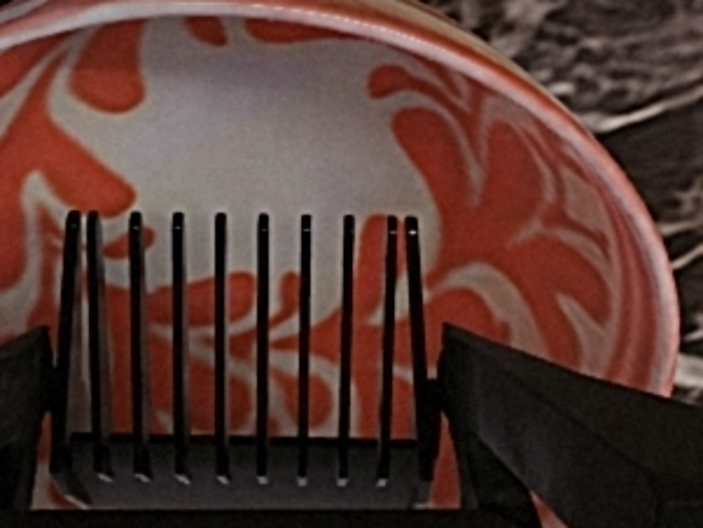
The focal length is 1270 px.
Which is nearer to the camera, would you say: the black clipper guard comb located at (92, 447) or the spot at (159, 223)? Answer in a sentence. I'd say the black clipper guard comb located at (92, 447).
Guess how far the spot at (575, 10) is from the lens. Give it in m. Tell me briefly. Looks like 0.195 metres.
How do the spot at (692, 414) and the spot at (293, 101) compare, which is closer to the camera? Answer in a sentence. I'd say the spot at (692, 414).
